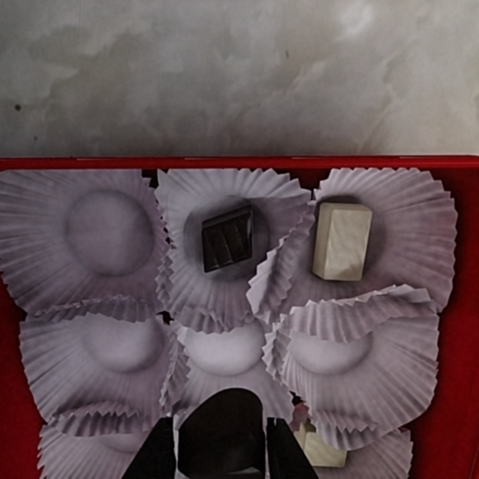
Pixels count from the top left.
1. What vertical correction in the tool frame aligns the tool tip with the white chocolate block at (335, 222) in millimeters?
up: 54
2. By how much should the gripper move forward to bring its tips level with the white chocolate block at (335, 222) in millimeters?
53
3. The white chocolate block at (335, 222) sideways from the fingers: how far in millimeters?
right: 49
